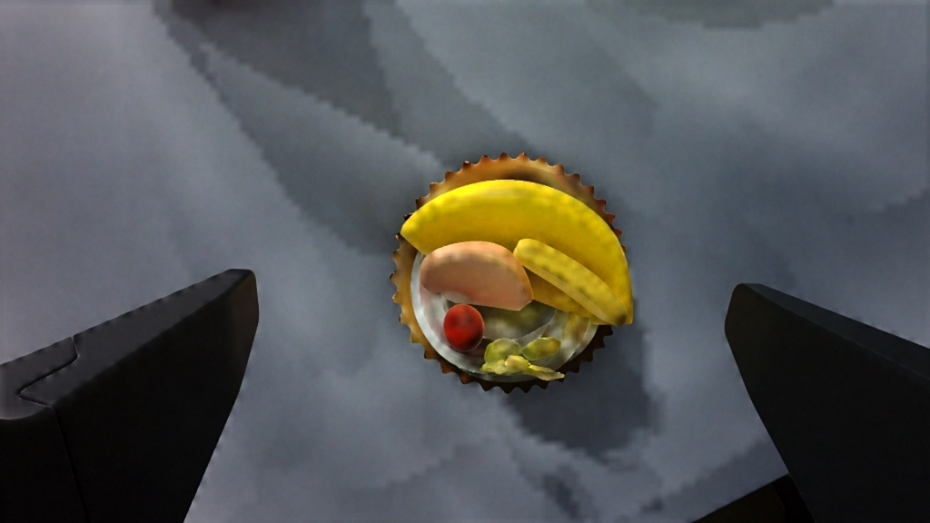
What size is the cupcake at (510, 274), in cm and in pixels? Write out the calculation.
Physical size ≈ 6.7 cm
Edges: (431, 182), (586, 361)
Size in the image = √((586 − 431)² + (361 − 182)²) = 237 px
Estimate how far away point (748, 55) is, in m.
0.216
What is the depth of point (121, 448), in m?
0.071
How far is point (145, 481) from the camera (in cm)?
7.7
